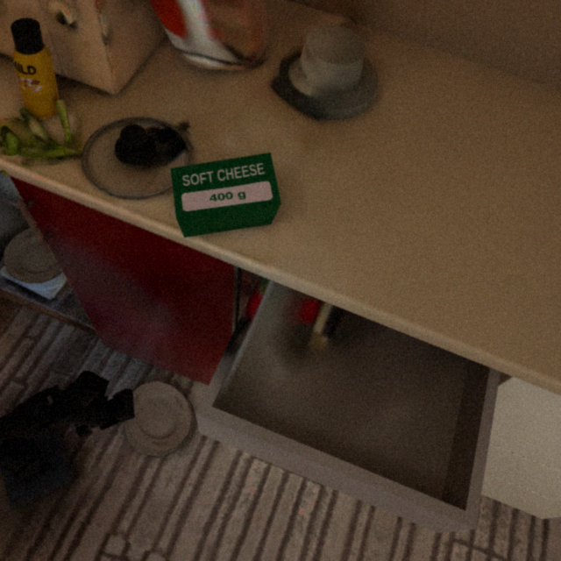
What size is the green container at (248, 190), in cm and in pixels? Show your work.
True size ≈ 14.3 cm
Opposite edges: (174, 203), (277, 187)
Size in pixels = √((277 - 174)² + (203 - 187)²) = 104 px
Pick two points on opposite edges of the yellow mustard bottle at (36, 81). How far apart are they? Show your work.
True size ≈ 11.2 cm
Opposite edges: (30, 48), (44, 119)
Size in pixels = √((44 - 30)² + (119 - 48)²) = 72 px
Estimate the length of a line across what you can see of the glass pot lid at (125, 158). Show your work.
True size ≈ 16.5 cm
Opposite edges: (81, 158), (192, 158)
Size in pixels = 192 - 81 = 111 px
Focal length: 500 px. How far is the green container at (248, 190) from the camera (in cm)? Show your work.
Depth = focal length × true size / size in pixels = 500 × 14.3 / 104 = 68.8 cm
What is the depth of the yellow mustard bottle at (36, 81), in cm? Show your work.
Depth = focal length × true size / size in pixels = 500 × 11.2 / 72 = 77.8 cm
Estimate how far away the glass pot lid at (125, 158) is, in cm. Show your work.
Depth = focal length × true size / size in pixels = 500 × 16.5 / 111 = 74.3 cm
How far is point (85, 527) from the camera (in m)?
1.237
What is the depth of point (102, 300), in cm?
111.2
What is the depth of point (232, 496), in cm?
130.4
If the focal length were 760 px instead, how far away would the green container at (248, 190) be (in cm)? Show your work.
Depth = focal length × true size / size in pixels = 760 × 14.3 / 104 = 104.5 cm
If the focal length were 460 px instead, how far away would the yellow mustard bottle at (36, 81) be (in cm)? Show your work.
Depth = focal length × true size / size in pixels = 460 × 11.2 / 72 = 71.6 cm
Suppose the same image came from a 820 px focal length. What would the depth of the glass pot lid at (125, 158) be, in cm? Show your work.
Depth = focal length × true size / size in pixels = 820 × 16.5 / 111 = 121.9 cm
